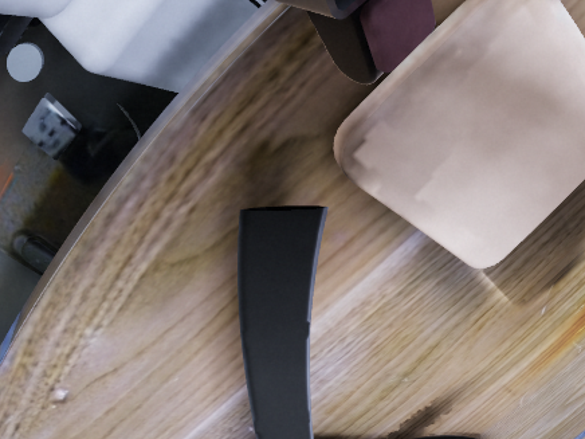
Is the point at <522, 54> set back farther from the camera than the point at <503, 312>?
no

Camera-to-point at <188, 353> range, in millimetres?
215 mm

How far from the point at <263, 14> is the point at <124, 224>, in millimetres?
91 mm

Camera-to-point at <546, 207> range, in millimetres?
195 mm

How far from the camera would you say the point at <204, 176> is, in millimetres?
173 mm

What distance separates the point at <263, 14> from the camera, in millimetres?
155 mm

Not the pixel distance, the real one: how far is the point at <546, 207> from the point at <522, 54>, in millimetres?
75 mm

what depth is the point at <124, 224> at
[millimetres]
176 mm

